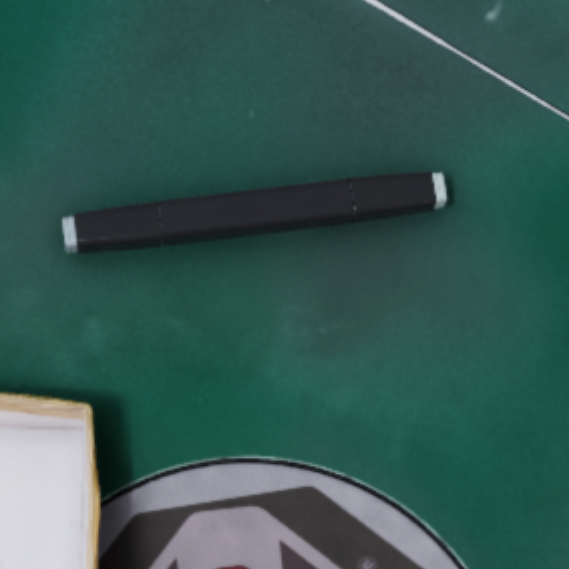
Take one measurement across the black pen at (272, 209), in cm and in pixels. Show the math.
Real size ≈ 7.4 cm
Edges: (161, 223), (351, 200)
Size in the image = sqrt((351 - 161)^2 + (223 - 200)^2) = 191 px
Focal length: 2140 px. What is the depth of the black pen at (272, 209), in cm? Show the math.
Depth = focal length * real size / size in the image = 2140 * 7.4 / 191 = 82.9 cm
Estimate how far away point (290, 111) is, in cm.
85.2
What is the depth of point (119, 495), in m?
0.808
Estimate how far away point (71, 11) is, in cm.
85.9
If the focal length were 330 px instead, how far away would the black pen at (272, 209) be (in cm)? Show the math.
Depth = focal length * real size / size in the image = 330 * 7.4 / 191 = 12.8 cm
